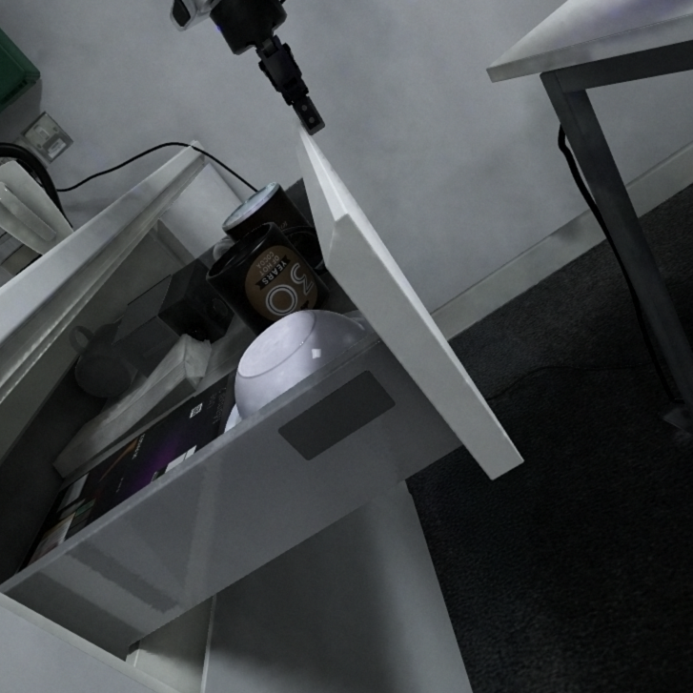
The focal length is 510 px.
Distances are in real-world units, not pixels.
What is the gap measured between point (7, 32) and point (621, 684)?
168.6 centimetres

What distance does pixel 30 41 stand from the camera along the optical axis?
113.0cm

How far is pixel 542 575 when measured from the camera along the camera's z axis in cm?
90.7

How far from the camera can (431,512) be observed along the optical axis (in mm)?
1158

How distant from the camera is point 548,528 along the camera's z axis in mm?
965

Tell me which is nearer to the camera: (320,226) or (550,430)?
(320,226)

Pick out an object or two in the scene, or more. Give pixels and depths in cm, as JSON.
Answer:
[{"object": "white mug", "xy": [0, 192], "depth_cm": 55.9}, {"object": "dark box", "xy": [139, 323], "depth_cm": 63.4}, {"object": "cup", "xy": [99, 358], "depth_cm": 69.0}, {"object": "folded white cloth", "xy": [90, 444], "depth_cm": 58.3}]

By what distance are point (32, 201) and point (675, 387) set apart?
3.755ft

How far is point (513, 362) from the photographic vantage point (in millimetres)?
1360

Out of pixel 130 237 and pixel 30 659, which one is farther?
pixel 130 237

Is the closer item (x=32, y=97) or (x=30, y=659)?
(x=30, y=659)

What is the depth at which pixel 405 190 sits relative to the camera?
1377 millimetres

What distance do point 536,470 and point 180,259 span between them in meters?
0.82

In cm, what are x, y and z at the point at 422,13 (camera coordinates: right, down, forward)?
(17.8, -77.7, 119.2)

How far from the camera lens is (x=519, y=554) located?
96.2cm

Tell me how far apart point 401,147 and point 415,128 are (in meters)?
0.06

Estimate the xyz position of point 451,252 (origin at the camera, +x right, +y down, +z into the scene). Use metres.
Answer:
(0.303, -0.273, 1.474)

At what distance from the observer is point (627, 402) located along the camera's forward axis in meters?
1.06
